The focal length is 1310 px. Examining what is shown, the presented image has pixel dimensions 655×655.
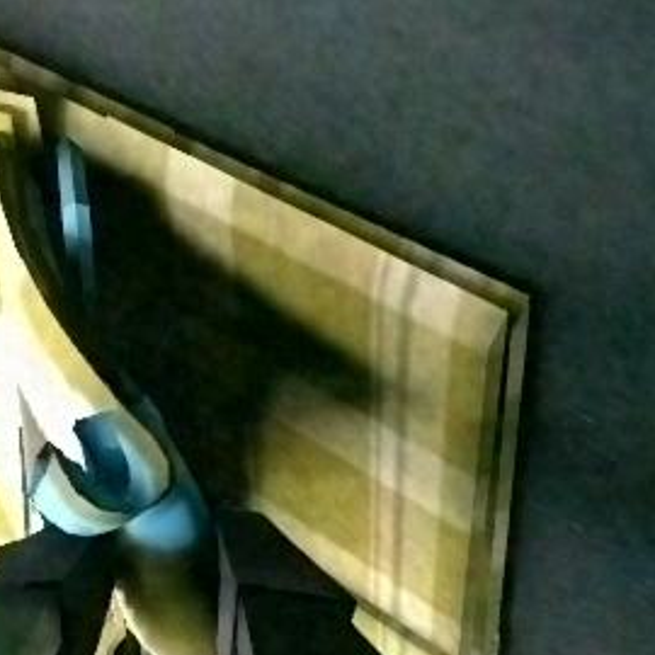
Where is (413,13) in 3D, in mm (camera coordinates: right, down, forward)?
(10, -38, 164)

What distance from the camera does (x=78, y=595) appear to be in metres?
0.163

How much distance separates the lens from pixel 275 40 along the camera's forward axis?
18.3 centimetres

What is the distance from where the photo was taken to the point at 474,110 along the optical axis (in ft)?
0.549

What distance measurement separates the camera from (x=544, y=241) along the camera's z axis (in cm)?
17.3

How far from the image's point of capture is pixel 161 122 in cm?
21.2

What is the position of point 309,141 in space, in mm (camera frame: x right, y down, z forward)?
(-3, -27, 191)

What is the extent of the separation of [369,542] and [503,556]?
0.025 m

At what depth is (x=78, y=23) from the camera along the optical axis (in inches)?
8.30

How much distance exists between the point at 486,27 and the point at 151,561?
77 millimetres

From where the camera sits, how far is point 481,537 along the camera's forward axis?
0.682 ft

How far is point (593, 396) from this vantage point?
184 millimetres

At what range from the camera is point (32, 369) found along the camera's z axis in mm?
185

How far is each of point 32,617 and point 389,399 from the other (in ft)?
0.236

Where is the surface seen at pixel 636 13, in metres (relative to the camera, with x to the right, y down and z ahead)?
(0.032, -0.033, 0.145)
